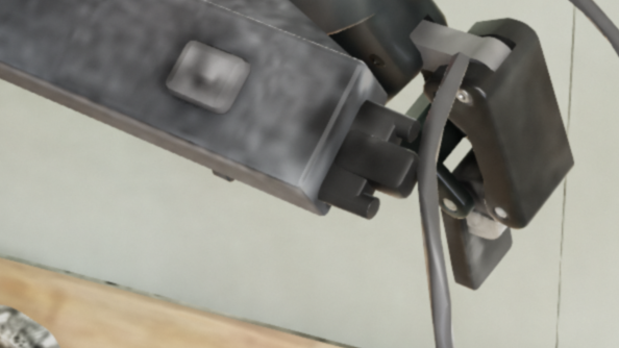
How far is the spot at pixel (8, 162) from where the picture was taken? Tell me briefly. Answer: 1.523 metres, roughly.
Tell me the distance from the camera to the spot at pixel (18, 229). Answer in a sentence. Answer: I'd say 1.553 metres.
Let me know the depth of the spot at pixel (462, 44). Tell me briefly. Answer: Somewhere near 0.896 metres.
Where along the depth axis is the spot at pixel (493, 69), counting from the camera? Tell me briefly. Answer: Depth: 0.888 metres.
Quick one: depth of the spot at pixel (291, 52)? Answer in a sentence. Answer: The depth is 0.805 metres.
